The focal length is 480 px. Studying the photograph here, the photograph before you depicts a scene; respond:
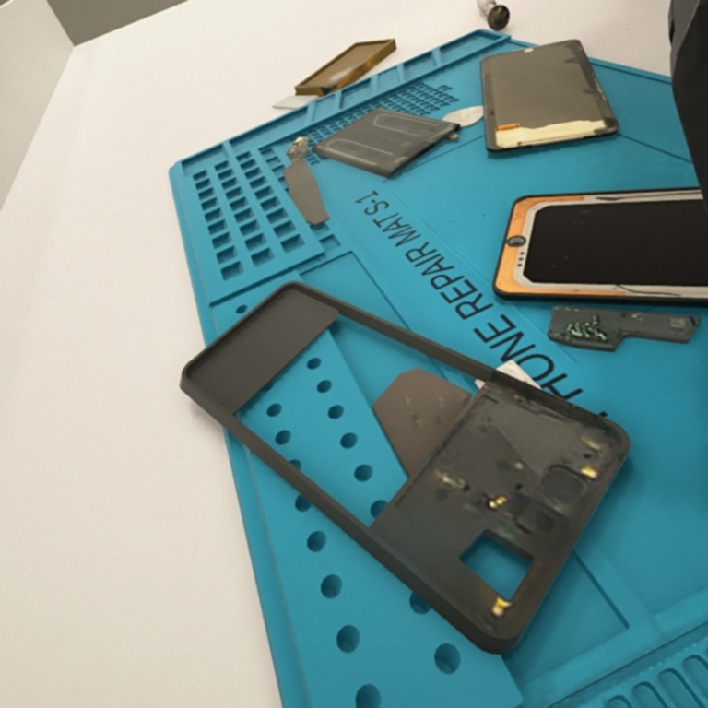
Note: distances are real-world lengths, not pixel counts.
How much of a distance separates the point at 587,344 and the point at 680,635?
0.294 feet

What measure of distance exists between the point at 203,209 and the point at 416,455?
0.825 ft

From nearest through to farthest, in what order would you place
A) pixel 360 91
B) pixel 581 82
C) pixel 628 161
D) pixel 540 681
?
pixel 540 681 < pixel 628 161 < pixel 581 82 < pixel 360 91

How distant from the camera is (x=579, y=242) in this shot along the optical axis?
20.0 cm

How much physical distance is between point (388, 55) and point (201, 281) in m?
0.335

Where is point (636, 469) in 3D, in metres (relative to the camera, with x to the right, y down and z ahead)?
(0.080, 0.033, 0.136)

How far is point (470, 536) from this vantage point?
128 mm

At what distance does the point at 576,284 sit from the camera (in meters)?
0.184

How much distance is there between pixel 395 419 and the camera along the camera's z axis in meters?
0.167

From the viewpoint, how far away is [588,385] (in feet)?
0.518

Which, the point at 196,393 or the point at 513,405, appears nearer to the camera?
the point at 513,405

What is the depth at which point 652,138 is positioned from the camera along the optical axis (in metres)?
0.244

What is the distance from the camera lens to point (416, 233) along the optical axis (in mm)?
242

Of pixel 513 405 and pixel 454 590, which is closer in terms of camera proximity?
pixel 454 590

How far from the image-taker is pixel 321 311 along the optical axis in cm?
21.0

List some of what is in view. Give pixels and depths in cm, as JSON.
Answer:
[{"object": "grey phone screen", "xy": [551, 80], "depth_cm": 31.2}, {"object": "brownish-gold container", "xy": [363, 55], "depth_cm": 46.0}, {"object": "dark grey phone component", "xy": [598, 329], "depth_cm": 16.9}, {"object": "grey phone battery", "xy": [384, 146], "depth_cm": 31.0}]

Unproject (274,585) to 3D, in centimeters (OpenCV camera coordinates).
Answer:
(-2.3, 6.7, 13.9)

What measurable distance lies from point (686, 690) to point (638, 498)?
0.143ft
